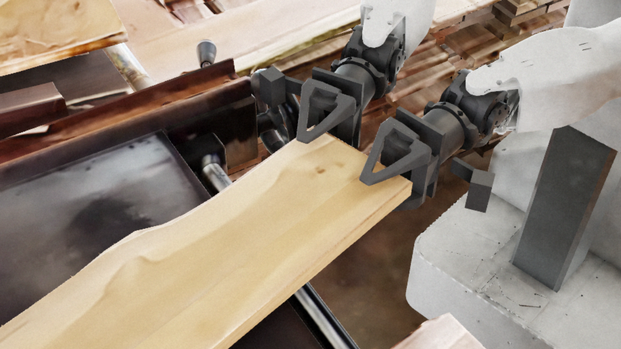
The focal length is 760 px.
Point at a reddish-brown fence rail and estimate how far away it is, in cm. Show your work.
Location: (113, 126)
Endpoints: (113, 100), (128, 141)
Span in pixels = sqrt((128 - 113)^2 + (141 - 100)^2) = 44 px
Real span ≈ 5.5 cm
Distance = focal length * real span / span in pixels = 760 * 5.5 / 44 = 95.0 cm
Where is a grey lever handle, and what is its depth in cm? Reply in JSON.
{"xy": [203, 48], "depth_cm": 111.9}
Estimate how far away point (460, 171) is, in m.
0.86
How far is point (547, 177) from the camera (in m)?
1.45
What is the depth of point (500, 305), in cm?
157.5
